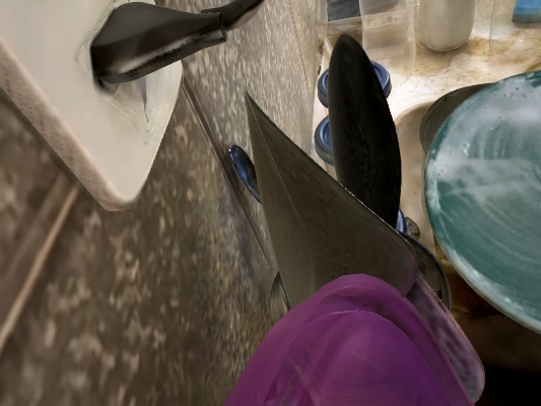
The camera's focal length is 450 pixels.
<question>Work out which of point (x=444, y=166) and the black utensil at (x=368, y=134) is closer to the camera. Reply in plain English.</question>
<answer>Between point (x=444, y=166) and the black utensil at (x=368, y=134), the one closer to the camera is the black utensil at (x=368, y=134).</answer>
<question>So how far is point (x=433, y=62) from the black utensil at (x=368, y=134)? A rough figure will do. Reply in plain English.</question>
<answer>The estimated distance from the black utensil at (x=368, y=134) to point (x=433, y=62) is 54 centimeters.</answer>
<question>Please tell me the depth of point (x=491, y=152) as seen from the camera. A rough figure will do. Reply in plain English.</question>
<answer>Looking through the camera, point (x=491, y=152) is about 46 centimeters away.</answer>
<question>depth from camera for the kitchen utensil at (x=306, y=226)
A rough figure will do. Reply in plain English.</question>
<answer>The kitchen utensil at (x=306, y=226) has a depth from the camera of 18 centimeters.</answer>
